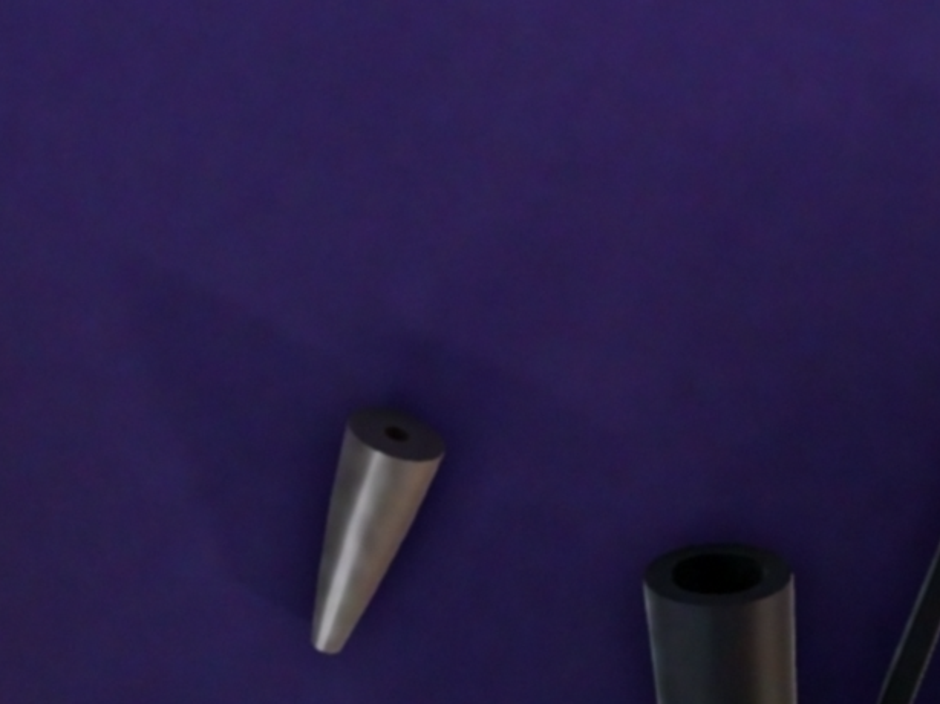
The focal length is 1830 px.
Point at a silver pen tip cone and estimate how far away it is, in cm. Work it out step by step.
Pixel: (360, 541)
Opposite edges: (313, 617), (406, 413)
Span in pixels = sqrt((406 - 313)^2 + (617 - 413)^2) = 224 px
Real span ≈ 1.8 cm
Distance from the camera = focal length * real span / span in pixels = 1830 * 1.8 / 224 = 14.7 cm
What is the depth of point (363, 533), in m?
0.136
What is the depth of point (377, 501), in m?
0.135
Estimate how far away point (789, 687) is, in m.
0.135
